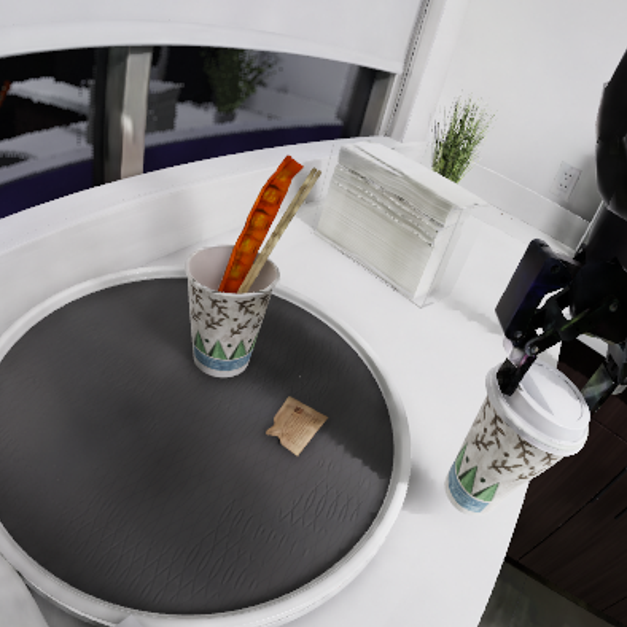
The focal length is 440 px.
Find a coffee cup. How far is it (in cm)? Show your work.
Pixel: (231, 317)
Edge pixels: (189, 298), (260, 324)
Span in pixels = √((260 - 189)² + (324 - 298)²) = 76 px
Actual span ≈ 7.1 cm
Distance = focal length × actual span / span in pixels = 440 × 7.1 / 76 = 41.1 cm
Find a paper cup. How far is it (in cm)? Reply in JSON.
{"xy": [489, 465], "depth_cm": 30.3}
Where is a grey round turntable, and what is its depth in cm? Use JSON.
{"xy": [112, 384], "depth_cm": 40.5}
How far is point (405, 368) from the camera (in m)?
0.555
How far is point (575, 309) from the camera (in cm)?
23.6
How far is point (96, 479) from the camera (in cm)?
32.8
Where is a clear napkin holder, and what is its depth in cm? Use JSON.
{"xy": [454, 239], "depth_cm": 60.0}
